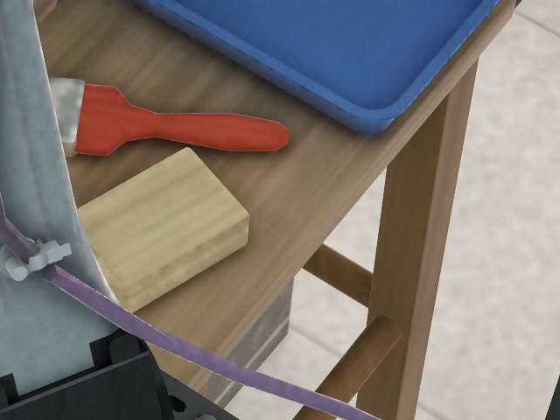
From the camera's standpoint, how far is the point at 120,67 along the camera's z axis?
1.312 meters

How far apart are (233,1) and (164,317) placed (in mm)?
238

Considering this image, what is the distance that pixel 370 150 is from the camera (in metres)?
1.286

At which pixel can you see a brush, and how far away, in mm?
[112, 124], 1268 mm

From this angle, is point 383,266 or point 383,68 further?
point 383,266

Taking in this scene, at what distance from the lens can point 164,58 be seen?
1.318m

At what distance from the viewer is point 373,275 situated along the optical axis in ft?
5.291

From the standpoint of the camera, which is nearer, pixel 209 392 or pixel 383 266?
pixel 383 266

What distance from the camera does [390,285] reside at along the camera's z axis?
1607 mm

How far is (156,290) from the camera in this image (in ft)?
3.956

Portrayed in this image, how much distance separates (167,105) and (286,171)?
0.087 meters

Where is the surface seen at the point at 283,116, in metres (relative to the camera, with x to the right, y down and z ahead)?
(0.002, -0.057, 1.297)

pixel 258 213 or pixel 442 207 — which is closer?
pixel 258 213

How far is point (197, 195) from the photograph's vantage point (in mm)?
1220

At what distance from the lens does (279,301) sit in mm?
2466

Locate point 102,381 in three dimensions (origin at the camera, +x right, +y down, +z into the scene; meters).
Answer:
(-0.063, 0.061, 0.751)

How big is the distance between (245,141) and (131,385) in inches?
20.58

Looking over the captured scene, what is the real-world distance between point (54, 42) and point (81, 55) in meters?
0.020
